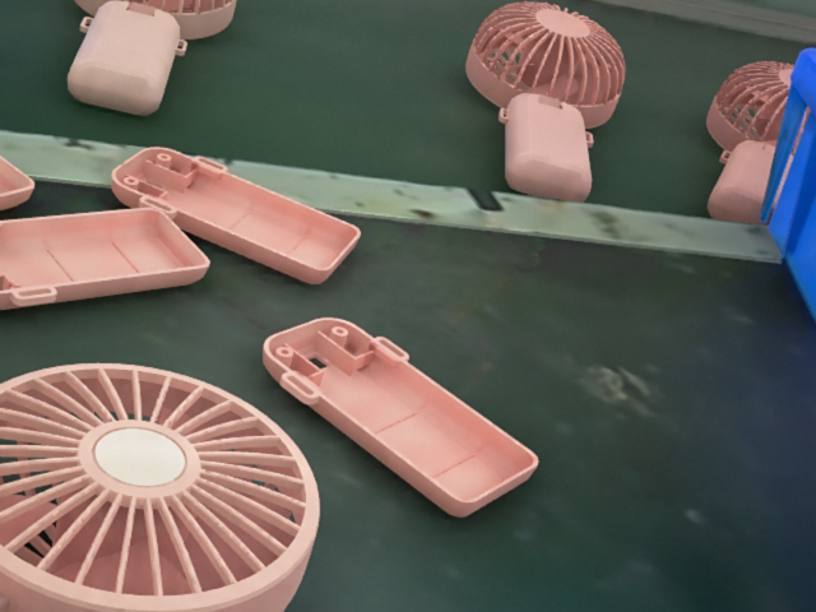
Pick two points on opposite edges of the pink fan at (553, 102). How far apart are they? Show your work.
Actual span ≈ 8.2 cm
Endpoints: (468, 76), (608, 120)
Span in the image = √((608 - 468)² + (120 - 76)²) = 147 px
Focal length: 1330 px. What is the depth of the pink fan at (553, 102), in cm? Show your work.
Distance from the camera = focal length · actual span / span in the image = 1330 · 8.2 / 147 = 74.2 cm
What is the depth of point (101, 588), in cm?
29.7
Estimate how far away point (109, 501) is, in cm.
30.7
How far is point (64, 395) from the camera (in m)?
0.325
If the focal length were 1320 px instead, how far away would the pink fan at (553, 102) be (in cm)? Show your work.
Distance from the camera = focal length · actual span / span in the image = 1320 · 8.2 / 147 = 73.6 cm
